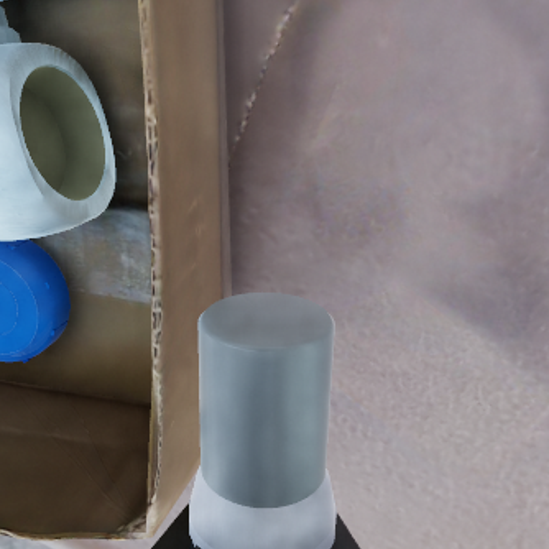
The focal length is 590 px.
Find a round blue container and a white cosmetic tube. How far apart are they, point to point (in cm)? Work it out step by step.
Round blue container: pixel (20, 295), depth ≈ 21.1 cm
White cosmetic tube: pixel (230, 543), depth ≈ 7.0 cm
Difference in the image plane ≈ 8.5 cm
Depth difference = 21.1 - 7.0 = 14.1 cm
Total distance = sqrt(difference in the image plane^2 + depth difference^2) = sqrt(8.5^2 + 14.1^2) = 16.5 cm
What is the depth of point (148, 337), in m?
0.220
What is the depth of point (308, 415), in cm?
6.7
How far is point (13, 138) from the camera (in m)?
0.153
